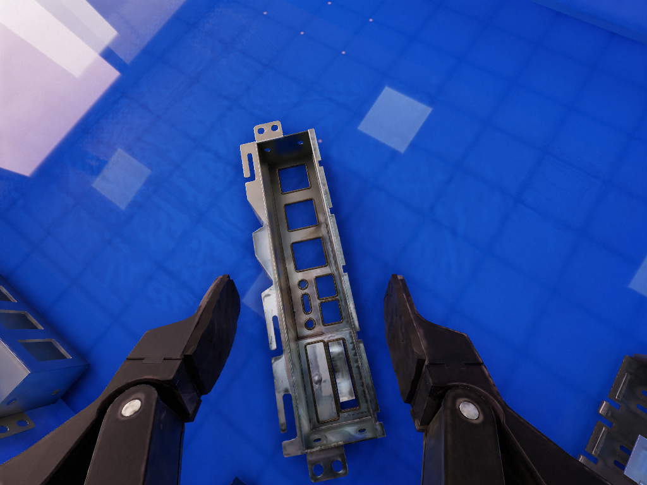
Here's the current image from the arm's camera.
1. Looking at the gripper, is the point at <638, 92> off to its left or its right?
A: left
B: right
B
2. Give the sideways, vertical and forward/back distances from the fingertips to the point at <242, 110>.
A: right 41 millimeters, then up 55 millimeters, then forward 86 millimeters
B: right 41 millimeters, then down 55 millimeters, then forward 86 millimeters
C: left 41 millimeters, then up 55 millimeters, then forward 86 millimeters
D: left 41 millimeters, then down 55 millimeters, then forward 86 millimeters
C
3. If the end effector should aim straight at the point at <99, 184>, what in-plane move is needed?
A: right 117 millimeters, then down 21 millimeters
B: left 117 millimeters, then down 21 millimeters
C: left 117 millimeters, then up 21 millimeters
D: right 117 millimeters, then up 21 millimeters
C
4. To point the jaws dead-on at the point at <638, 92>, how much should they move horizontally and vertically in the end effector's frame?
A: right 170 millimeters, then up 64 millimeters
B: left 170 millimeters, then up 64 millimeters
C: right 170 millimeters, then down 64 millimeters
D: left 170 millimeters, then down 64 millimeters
A
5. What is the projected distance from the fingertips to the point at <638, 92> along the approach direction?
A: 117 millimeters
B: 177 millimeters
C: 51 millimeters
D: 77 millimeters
D
